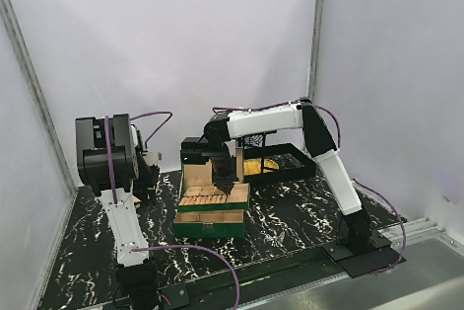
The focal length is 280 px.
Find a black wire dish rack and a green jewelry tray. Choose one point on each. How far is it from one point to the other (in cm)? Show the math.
Black wire dish rack: at (262, 177), depth ≈ 114.1 cm
Green jewelry tray: at (201, 193), depth ≈ 93.1 cm
Offset in the image plane ≈ 23.3 cm
Depth offset = 114.1 − 93.1 = 21.0 cm
Straight-line distance = √(offset in the image plane² + depth offset²) = √(23.3² + 21.0²) = 31.4 cm
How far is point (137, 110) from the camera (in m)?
1.228
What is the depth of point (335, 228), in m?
0.928
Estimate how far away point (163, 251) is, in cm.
86.5
